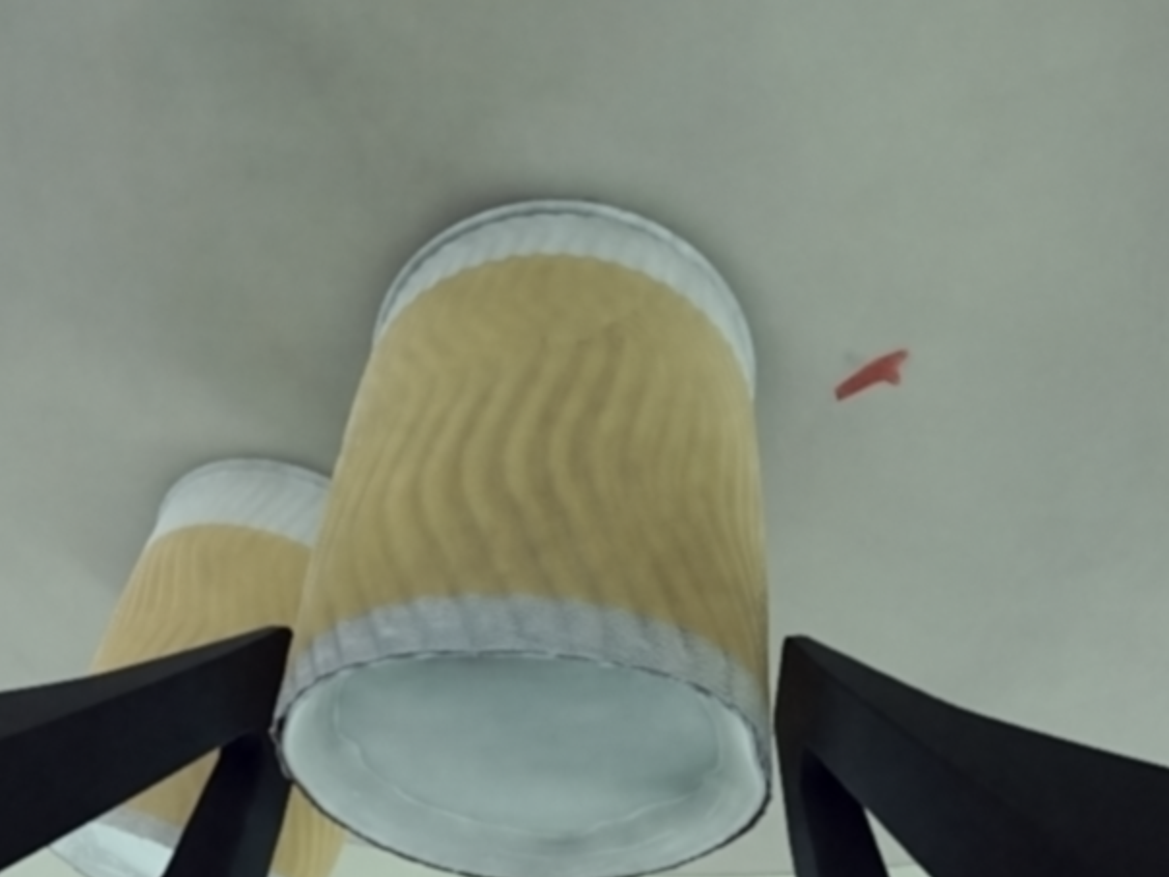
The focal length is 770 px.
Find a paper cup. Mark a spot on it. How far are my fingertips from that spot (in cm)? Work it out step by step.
Where the fingertips would meet: at (533, 681), depth ≈ 8.9 cm
Paper cup: at (528, 692), depth ≈ 6.9 cm
Forward = object depth - fingertip depth = 6.9 - 8.9 = -2.0 cm
Right of the fingertips ≈ 0.2 cm
Down from the fingertips ≈ -0.7 cm
Distance = √(forward² + right² + down²) = √((-2.0)² + 0.2² + (-0.7)²) = 2.1 cm
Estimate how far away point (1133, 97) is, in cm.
11.2
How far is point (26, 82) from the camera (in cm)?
10.9
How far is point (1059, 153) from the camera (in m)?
0.118
